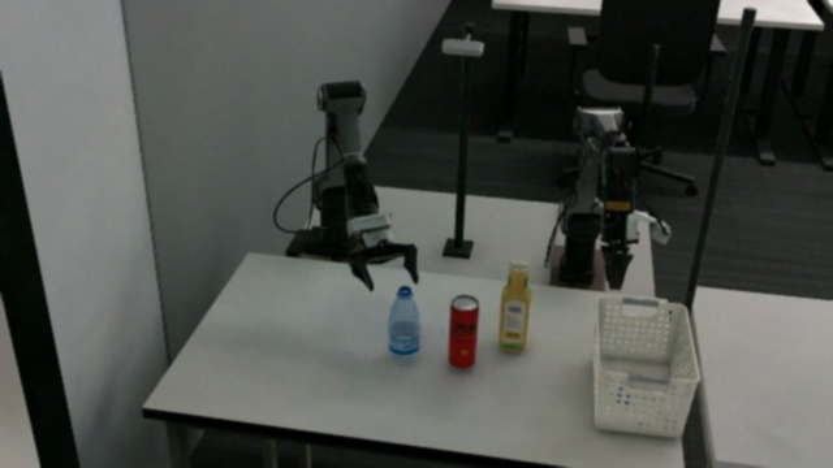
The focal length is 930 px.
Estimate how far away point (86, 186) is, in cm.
176.5
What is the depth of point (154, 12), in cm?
217.2
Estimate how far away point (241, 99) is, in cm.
281.3
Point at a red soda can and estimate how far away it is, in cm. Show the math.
Pixel: (460, 354)
Edges: (461, 370), (465, 295)
Size in the image = sqrt((465 - 461)^2 + (370 - 295)^2) = 75 px
Real size ≈ 15.2 cm
Distance = focal length * real size / size in the image = 930 * 15.2 / 75 = 188.5 cm
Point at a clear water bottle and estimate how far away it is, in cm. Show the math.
Pixel: (402, 352)
Edges: (404, 286), (404, 362)
Size in the image = 362 - 286 = 76 px
Real size ≈ 15.9 cm
Distance = focal length * real size / size in the image = 930 * 15.9 / 76 = 194.6 cm
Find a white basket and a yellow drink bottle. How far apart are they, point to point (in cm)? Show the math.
White basket: pixel (639, 380), depth ≈ 163.4 cm
Yellow drink bottle: pixel (518, 338), depth ≈ 190.6 cm
Gap in the image plane ≈ 18.7 cm
Depth gap = 190.6 - 163.4 = 27.2 cm
Straight-line distance = sqrt(gap in the image plane^2 + depth gap^2) = sqrt(18.7^2 + 27.2^2) = 33.0 cm
